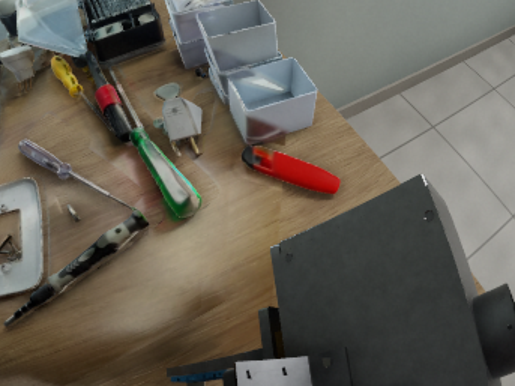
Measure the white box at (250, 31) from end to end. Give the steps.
Real size ≈ 7.1 cm
Opposite edges: (205, 44), (275, 24)
Apparent size = √((275 − 205)² + (44 − 24)²) = 73 px
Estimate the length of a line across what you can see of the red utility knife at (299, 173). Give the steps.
Real size ≈ 10.0 cm
Opposite edges: (241, 152), (339, 187)
Apparent size = √((339 − 241)² + (187 − 152)²) = 104 px
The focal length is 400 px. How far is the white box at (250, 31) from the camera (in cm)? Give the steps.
Depth = focal length × real size ÷ apparent size = 400 × 7.1 ÷ 73 = 38.9 cm
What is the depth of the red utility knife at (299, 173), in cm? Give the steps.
Depth = focal length × real size ÷ apparent size = 400 × 10.0 ÷ 104 = 38.5 cm
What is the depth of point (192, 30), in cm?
44.0
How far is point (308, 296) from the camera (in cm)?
16.1
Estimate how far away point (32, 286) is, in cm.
32.0
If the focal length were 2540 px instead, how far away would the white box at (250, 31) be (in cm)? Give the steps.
Depth = focal length × real size ÷ apparent size = 2540 × 7.1 ÷ 73 = 247.0 cm
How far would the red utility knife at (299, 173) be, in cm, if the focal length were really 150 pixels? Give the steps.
Depth = focal length × real size ÷ apparent size = 150 × 10.0 ÷ 104 = 14.4 cm
